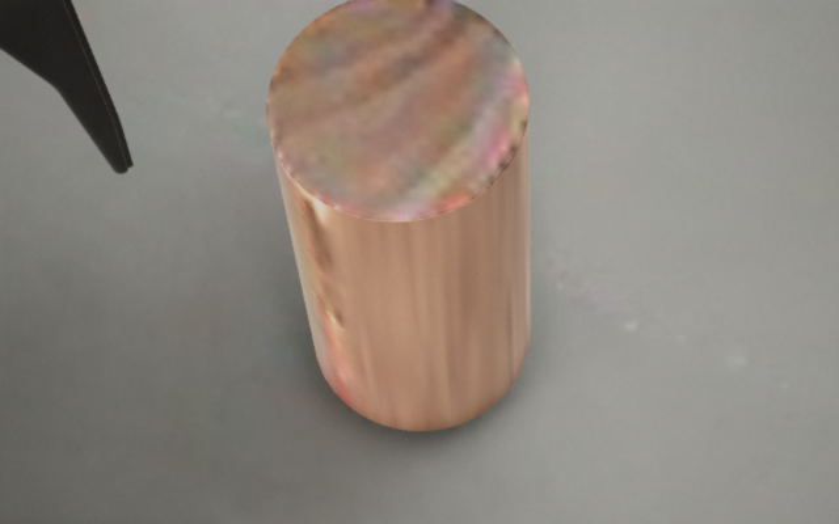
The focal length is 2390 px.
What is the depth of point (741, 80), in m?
0.507
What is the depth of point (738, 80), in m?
0.507
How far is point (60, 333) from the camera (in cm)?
48.9
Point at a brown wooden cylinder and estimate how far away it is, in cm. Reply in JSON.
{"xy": [420, 334], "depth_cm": 43.3}
